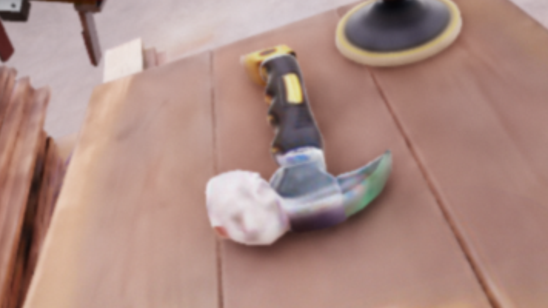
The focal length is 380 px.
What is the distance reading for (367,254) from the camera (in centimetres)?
18.8

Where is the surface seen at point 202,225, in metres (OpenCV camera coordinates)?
(-0.043, 0.045, 0.231)

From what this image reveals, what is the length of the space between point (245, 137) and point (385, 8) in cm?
14.6

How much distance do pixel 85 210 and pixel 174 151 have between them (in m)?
0.073

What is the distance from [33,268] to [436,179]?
0.516 meters

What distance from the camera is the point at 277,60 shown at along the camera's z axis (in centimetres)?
28.5

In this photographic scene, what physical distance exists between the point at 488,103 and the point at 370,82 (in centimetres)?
8.1

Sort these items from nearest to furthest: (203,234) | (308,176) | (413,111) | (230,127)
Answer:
(308,176) → (203,234) → (413,111) → (230,127)

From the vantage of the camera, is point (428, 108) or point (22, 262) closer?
point (428, 108)

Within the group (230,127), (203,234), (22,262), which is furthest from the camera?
(22,262)

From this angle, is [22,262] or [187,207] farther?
[22,262]

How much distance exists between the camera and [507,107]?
0.227 meters

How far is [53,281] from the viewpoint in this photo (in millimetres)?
234

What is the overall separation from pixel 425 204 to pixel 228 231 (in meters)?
0.106

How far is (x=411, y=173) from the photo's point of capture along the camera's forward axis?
0.214 meters

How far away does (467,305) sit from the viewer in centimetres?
15.8

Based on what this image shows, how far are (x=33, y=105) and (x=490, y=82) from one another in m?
0.706

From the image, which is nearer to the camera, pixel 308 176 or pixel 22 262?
pixel 308 176

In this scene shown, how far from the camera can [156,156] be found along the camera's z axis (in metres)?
0.289

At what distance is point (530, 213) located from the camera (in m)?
0.178

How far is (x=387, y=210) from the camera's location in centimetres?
20.2

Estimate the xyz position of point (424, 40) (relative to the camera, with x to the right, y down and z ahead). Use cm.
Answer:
(11.2, -8.3, 28.0)

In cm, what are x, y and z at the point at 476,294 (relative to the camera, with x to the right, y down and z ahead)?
(9.1, 6.3, 16.0)
